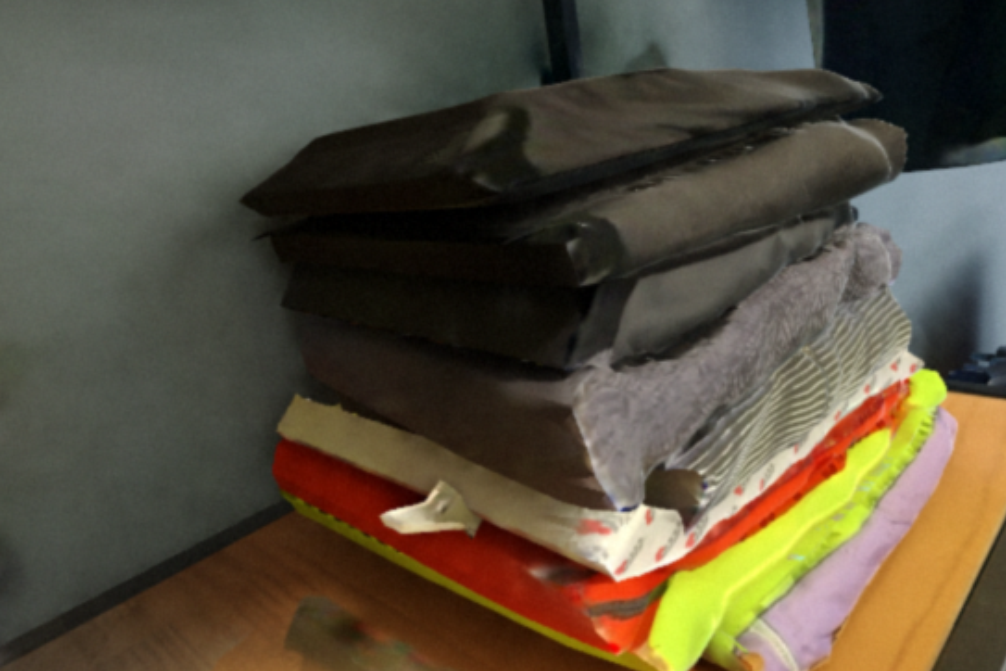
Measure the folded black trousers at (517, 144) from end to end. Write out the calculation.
Physical span: about 29.6 cm
Edges: (250, 189), (870, 86)
Span in pixels = sqrt((870 - 250)^2 + (189 - 86)^2) = 628 px
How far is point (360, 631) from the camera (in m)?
0.31
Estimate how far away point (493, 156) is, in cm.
22.8
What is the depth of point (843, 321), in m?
0.33
